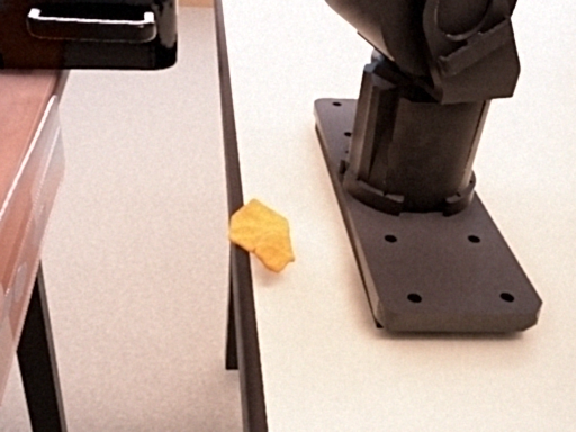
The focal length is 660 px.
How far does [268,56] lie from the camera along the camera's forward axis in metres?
0.52

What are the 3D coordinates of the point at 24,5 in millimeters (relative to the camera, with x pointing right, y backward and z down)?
(-172, -431, -138)

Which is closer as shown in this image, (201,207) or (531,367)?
(531,367)

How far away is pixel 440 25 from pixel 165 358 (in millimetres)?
1049

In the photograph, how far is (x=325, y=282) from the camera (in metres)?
0.30

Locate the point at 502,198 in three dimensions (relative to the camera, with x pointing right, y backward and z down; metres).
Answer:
(0.121, -0.373, -0.010)

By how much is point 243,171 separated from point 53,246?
117.5 cm

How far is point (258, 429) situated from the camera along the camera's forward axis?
0.23 m

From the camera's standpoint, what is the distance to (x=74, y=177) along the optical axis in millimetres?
1671

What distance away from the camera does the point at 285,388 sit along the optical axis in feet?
0.81

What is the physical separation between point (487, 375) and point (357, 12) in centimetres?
15.3

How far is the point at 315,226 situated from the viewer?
33.3 centimetres

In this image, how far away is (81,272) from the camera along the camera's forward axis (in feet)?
4.51

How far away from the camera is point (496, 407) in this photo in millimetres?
248

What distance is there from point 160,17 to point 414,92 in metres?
0.23

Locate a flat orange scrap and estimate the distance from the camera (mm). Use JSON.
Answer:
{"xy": [254, 219], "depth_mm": 317}

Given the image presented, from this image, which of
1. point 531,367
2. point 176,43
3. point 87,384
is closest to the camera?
point 531,367

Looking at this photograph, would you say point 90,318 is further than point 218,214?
No
